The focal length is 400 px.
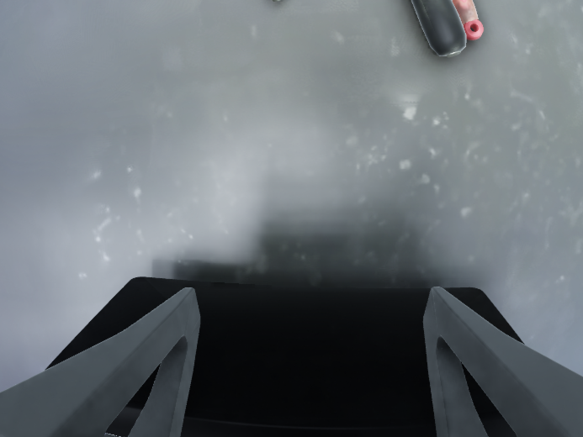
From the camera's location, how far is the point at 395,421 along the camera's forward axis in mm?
129

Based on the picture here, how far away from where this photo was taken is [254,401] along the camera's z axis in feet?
0.46

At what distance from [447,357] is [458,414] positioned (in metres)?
0.02

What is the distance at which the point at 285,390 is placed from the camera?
14.7 cm

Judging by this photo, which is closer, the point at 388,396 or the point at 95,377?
the point at 95,377

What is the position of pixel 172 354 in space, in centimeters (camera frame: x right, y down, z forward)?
(-3.4, 3.9, 10.6)

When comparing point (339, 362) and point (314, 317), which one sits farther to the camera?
point (314, 317)

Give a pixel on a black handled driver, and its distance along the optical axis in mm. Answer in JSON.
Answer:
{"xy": [436, 6], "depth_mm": 213}

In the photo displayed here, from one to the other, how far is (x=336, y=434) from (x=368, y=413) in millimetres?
14

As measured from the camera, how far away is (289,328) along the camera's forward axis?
0.628ft

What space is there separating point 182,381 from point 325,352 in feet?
0.27

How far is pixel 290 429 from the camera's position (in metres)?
0.13

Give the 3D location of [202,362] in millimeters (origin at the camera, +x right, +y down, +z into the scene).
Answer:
(-38, 62, 162)

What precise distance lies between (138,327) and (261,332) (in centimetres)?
10.7

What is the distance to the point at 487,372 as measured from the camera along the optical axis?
0.07 meters

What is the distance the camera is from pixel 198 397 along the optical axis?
0.14m

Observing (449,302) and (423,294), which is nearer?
(449,302)

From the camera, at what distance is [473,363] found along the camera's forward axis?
7.7 centimetres
